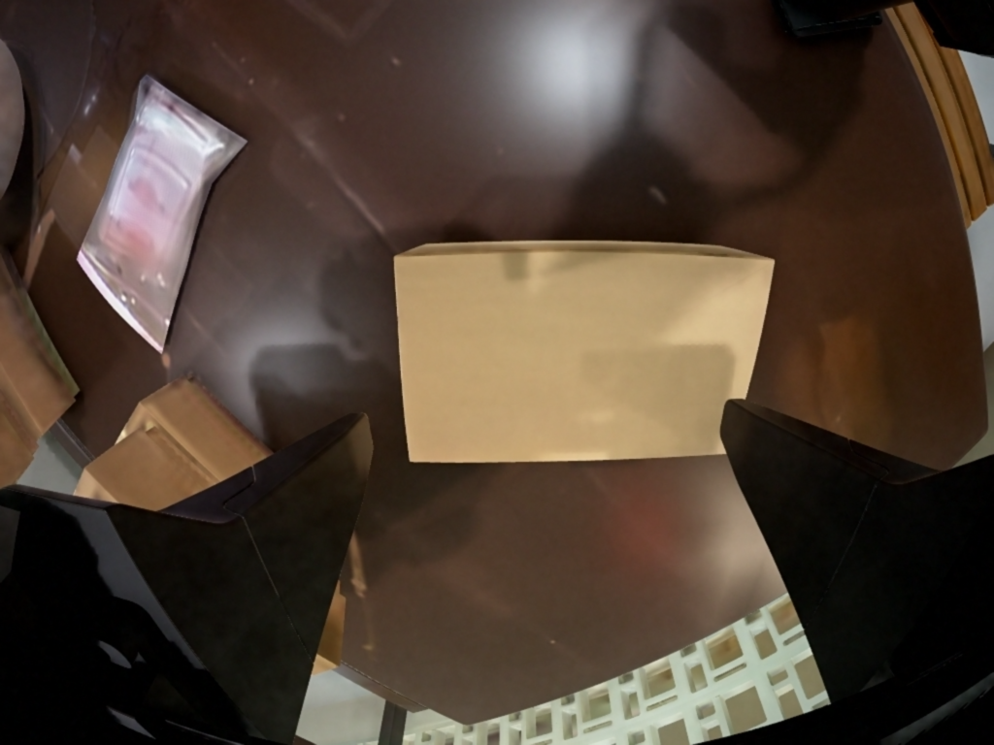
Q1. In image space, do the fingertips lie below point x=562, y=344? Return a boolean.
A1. true

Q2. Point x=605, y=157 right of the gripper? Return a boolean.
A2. true

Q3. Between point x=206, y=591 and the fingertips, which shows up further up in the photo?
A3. the fingertips

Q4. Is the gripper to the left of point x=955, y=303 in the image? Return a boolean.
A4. true

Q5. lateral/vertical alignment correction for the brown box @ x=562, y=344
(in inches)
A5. right: 0.4 inches, up: 0.0 inches

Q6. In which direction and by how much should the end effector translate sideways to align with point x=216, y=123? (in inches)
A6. left: 5.4 inches

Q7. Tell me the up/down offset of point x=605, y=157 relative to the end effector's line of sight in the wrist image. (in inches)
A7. up: 2.6 inches

